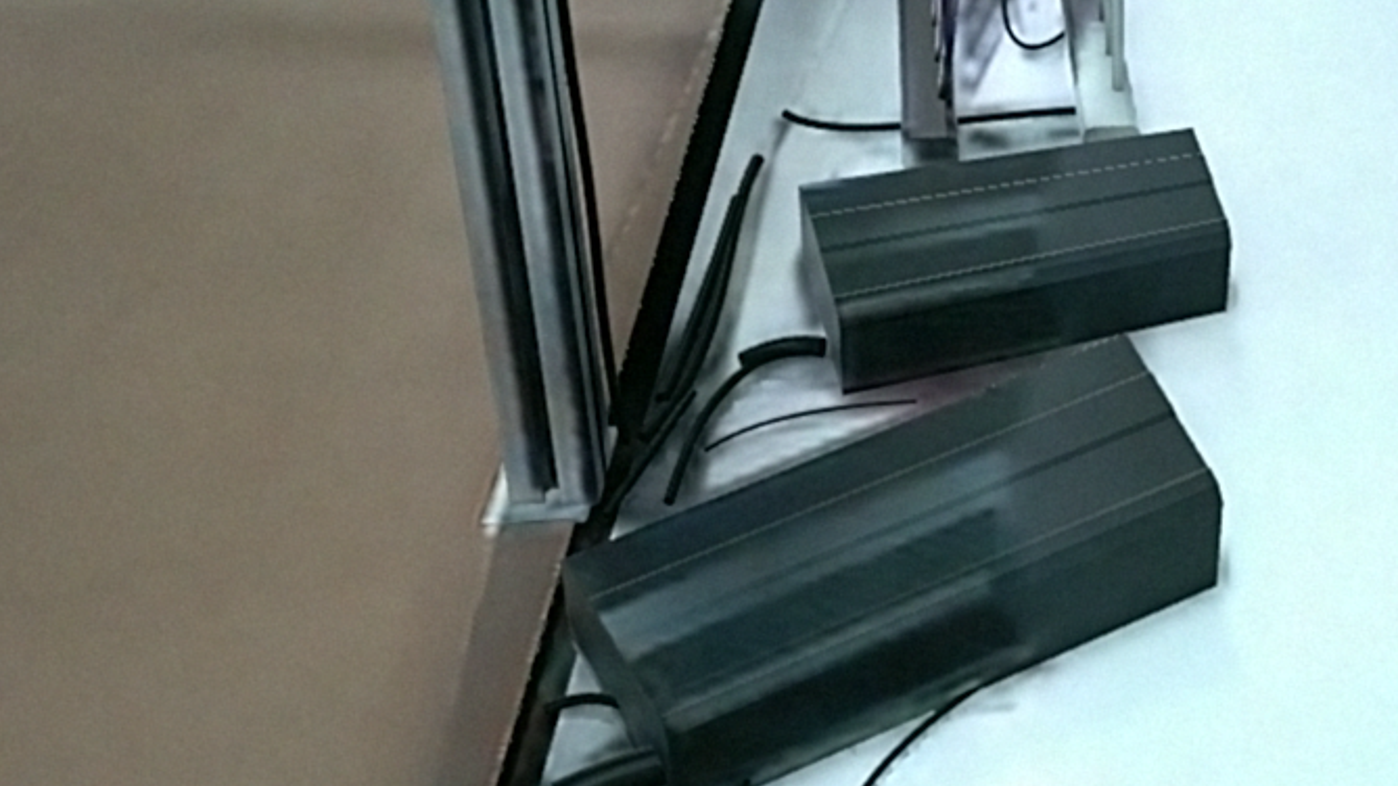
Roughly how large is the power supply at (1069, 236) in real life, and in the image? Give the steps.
Actual size ≈ 22.5 cm
Endpoints: (812, 292), (1222, 203)
Size in the image = √((1222 - 812)² + (292 - 203)²) = 420 px
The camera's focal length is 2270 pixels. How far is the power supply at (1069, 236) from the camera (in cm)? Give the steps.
Distance from the camera = focal length × actual size / size in the image = 2270 × 22.5 / 420 = 121.6 cm
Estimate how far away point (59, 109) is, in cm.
141.2
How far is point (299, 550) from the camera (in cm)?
107.7
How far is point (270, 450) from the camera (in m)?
1.138
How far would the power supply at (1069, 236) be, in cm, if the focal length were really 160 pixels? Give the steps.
Distance from the camera = focal length × actual size / size in the image = 160 × 22.5 / 420 = 8.6 cm
